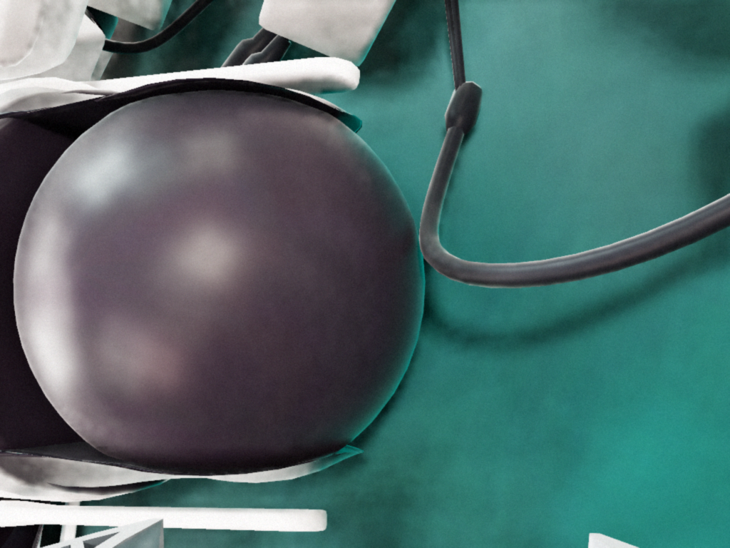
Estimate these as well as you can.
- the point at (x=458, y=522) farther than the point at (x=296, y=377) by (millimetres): 35
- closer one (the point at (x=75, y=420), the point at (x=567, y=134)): point at (x=75, y=420)
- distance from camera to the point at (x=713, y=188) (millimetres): 182
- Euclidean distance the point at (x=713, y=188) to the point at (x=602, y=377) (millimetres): 47
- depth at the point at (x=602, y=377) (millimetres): 188
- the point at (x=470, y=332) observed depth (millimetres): 216
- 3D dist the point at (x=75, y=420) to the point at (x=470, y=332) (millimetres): 96
